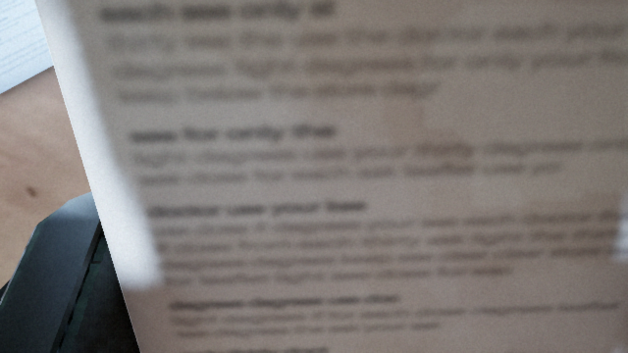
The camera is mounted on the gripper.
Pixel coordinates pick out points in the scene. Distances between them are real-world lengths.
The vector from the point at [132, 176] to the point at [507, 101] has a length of 4 cm.
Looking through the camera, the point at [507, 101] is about 6 cm away.
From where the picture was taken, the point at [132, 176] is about 7 cm away.
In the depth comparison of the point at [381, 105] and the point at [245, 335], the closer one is the point at [381, 105].
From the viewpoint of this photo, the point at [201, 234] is 7 cm away.
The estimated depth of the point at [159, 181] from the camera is 7 cm.
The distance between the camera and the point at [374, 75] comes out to 6 cm.
